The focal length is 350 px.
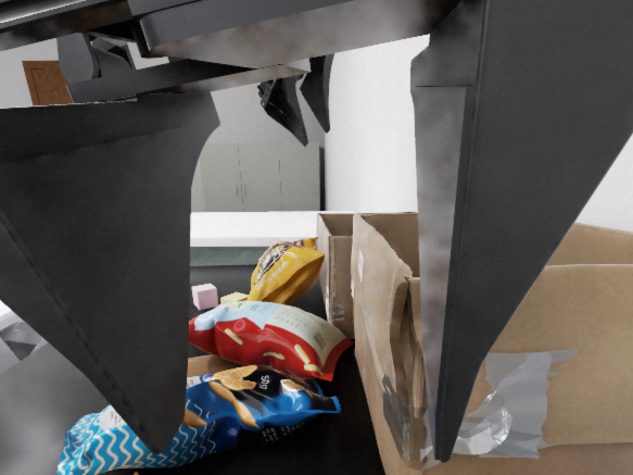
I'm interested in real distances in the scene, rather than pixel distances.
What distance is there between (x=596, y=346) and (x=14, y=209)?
218mm

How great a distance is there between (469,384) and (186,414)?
26.8 centimetres

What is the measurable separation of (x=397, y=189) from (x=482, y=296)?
3.071 ft

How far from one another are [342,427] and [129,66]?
0.646 meters

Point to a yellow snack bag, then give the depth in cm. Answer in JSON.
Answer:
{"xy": [282, 262], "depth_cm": 53.1}

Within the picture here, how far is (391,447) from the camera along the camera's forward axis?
0.209 m

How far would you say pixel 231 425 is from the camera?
0.273 m

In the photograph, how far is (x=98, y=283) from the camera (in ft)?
0.243

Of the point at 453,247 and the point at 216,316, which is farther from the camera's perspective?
the point at 216,316

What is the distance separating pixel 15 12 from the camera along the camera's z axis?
0.057m

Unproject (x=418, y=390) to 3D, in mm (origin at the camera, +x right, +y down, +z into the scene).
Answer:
(49, 76, 153)

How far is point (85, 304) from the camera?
0.070 metres

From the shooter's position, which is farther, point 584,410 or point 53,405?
point 53,405

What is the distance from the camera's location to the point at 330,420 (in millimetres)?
310

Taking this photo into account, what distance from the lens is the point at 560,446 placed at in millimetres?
169

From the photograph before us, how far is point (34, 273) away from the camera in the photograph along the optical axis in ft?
0.208

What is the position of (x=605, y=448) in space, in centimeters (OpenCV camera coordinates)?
(16.1, 12.0, 17.0)

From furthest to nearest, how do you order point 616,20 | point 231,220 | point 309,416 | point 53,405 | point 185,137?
point 231,220 > point 53,405 > point 309,416 > point 185,137 > point 616,20
